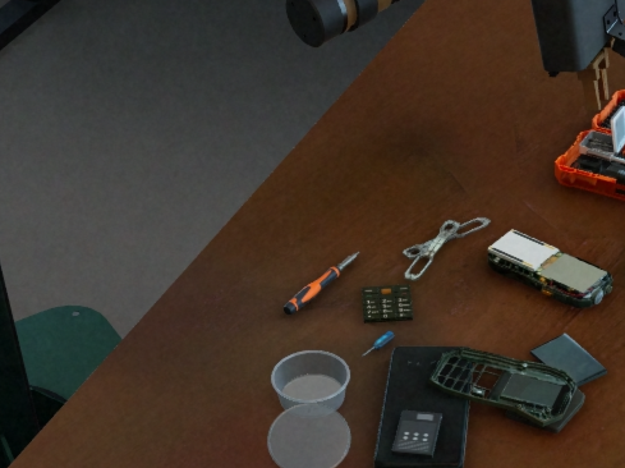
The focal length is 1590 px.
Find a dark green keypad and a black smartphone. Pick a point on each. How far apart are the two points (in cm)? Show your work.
Dark green keypad: at (395, 302), depth ≈ 153.2 cm
Black smartphone: at (399, 385), depth ≈ 142.8 cm
Difference in the image plane ≈ 8.6 cm
Depth difference = 153.2 - 142.8 = 10.4 cm
Straight-line distance = sqrt(difference in the image plane^2 + depth difference^2) = sqrt(8.6^2 + 10.4^2) = 13.5 cm
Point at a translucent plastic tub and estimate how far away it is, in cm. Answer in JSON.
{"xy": [313, 405], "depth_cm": 140.1}
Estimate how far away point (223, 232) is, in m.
1.648
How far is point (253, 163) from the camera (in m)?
3.099
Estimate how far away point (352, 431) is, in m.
1.411
